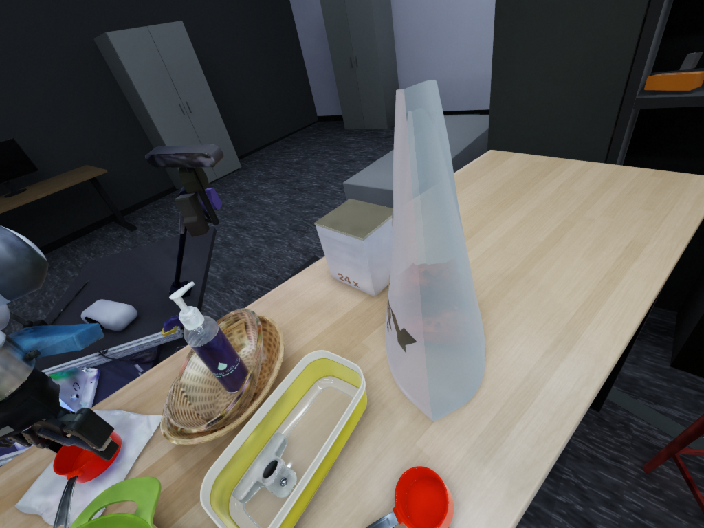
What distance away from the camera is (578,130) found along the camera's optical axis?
3.565 ft

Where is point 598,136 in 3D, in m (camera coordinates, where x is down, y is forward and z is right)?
(-0.423, 1.061, 0.817)

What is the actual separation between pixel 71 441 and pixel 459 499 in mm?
500

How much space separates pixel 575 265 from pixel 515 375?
29.7cm

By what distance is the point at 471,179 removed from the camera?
1006 millimetres

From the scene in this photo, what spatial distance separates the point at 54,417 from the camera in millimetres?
406

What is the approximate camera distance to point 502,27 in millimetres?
1061

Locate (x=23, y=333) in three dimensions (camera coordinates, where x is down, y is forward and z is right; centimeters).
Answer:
(9.6, 44.4, -45.6)

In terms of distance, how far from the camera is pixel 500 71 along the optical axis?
1.136m

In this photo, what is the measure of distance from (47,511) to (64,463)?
0.062 m

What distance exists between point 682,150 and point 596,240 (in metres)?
1.039

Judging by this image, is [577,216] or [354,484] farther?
[577,216]

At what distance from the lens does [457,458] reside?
40.7cm

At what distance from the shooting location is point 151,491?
369 millimetres

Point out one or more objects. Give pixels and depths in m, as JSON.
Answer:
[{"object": "red measuring cup", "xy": [412, 496], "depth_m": 0.379}, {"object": "stool", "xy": [661, 458], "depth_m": 1.032}, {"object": "pump bottle", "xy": [211, 342], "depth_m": 0.462}, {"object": "brown wicker basket", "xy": [198, 407], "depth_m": 0.509}, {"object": "green bowl", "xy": [148, 493], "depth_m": 0.367}, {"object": "translucent plastic bag", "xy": [416, 351], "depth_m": 0.344}]

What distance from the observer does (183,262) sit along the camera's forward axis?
4.418 ft

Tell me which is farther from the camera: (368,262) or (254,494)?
(368,262)

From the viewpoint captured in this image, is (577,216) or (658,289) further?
(577,216)
